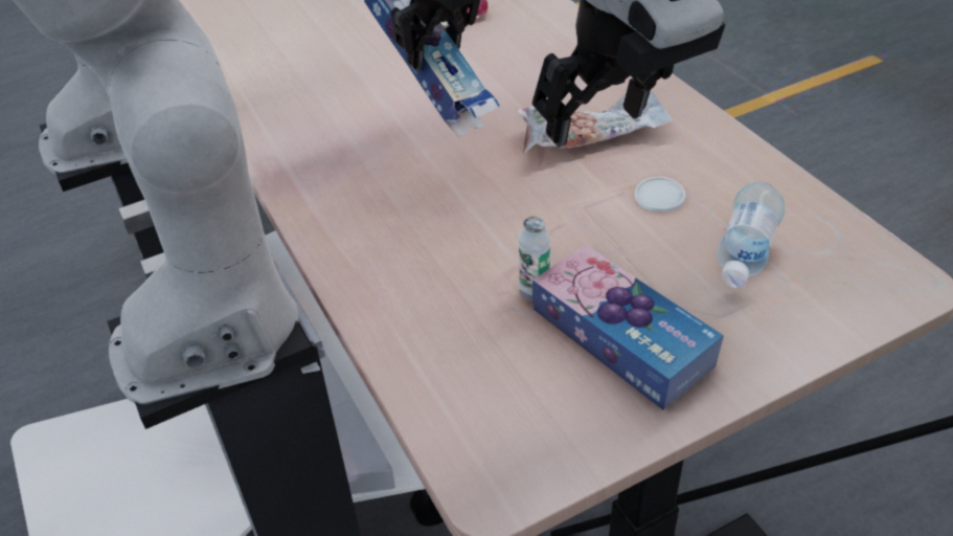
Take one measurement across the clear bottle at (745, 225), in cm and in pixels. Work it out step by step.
True size ≈ 5.6 cm
Edges: (730, 220), (773, 235)
Size in the image = sqrt((773 - 730)^2 + (235 - 220)^2) = 46 px
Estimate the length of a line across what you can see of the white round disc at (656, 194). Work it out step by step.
True size ≈ 7.0 cm
Edges: (634, 194), (684, 194)
Size in the image = 684 - 634 = 50 px
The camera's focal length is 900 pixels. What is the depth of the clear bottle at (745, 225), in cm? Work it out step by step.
Distance from the camera = focal length * true size / size in the image = 900 * 5.6 / 46 = 109.6 cm
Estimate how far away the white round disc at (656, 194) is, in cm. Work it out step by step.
Distance from the camera = focal length * true size / size in the image = 900 * 7.0 / 50 = 126.0 cm
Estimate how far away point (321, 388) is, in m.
1.14
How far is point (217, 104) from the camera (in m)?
0.80
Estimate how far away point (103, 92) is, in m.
1.33
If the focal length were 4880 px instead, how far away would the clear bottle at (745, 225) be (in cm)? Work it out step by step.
Distance from the camera = focal length * true size / size in the image = 4880 * 5.6 / 46 = 594.1 cm
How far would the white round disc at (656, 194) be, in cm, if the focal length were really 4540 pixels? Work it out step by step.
Distance from the camera = focal length * true size / size in the image = 4540 * 7.0 / 50 = 635.6 cm
